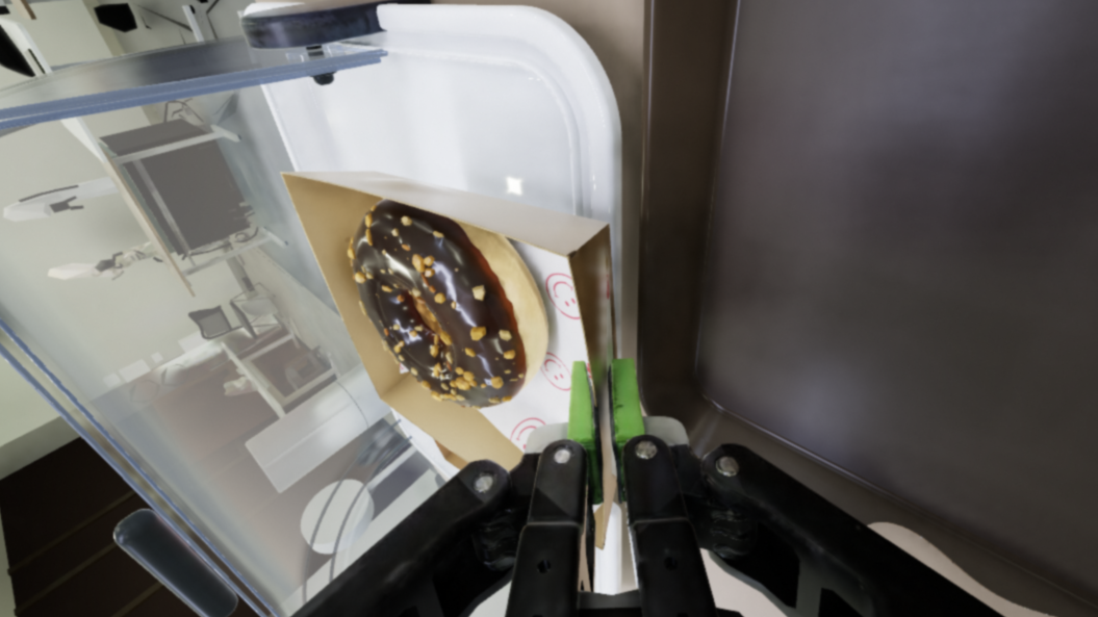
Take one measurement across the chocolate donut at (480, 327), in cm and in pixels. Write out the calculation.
Real size ≈ 8.5 cm
Edge pixels: (365, 214), (531, 380)
Apparent size = sqrt((531 - 365)^2 + (380 - 214)^2) = 235 px
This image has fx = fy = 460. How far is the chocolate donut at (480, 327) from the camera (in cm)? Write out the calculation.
Depth = focal length * real size / apparent size = 460 * 8.5 / 235 = 16.6 cm
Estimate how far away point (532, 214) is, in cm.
14.4
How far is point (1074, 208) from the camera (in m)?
0.111
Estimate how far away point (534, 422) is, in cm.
21.5
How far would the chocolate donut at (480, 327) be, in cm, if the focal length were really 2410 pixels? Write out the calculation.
Depth = focal length * real size / apparent size = 2410 * 8.5 / 235 = 87.2 cm
